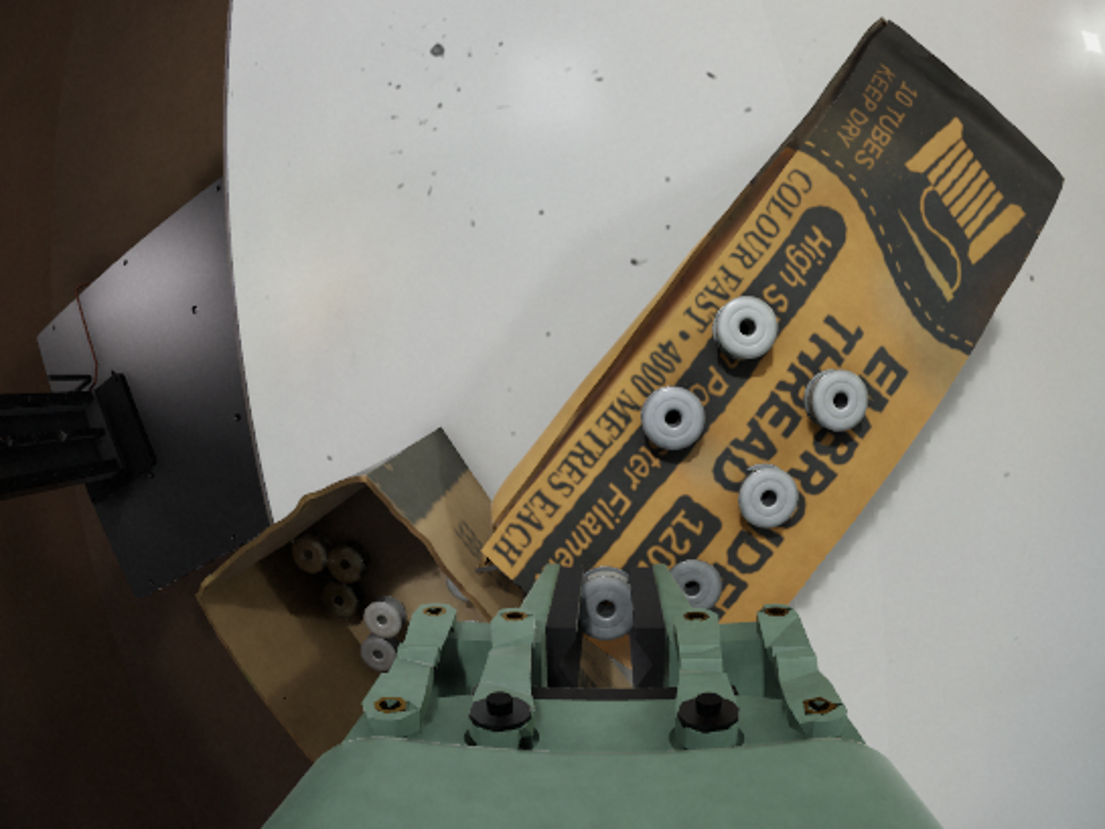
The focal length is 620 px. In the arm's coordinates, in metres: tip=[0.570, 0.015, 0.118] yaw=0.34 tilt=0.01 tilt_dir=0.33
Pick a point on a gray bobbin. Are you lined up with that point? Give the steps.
Gray bobbin: pixel (755, 321)
Going straight down, the gripper lands at: (605, 570)
Error right in the picture ≈ 0.051 m
Error up in the picture ≈ 0.091 m
Picture right, in the arm's axes = (cos(yaw), sin(yaw)) = (cos(0.34), sin(0.34)) = (0.943, 0.333)
Picture up, in the arm's axes = (-sin(yaw), cos(yaw)) = (-0.333, 0.943)
Move = error right × picture right + error up × picture up = 0.051 × (0.943, 0.333) + 0.091 × (-0.333, 0.943) = (0.018, 0.103) m
New position = tip + move = (0.570, 0.015) + (0.018, 0.103) = (0.588, 0.118) m
Length of the move = √(0.018² + 0.103²) = 0.105 m
Lined up (within 0.02 m)? 0.105 ≥ 0.02, so no
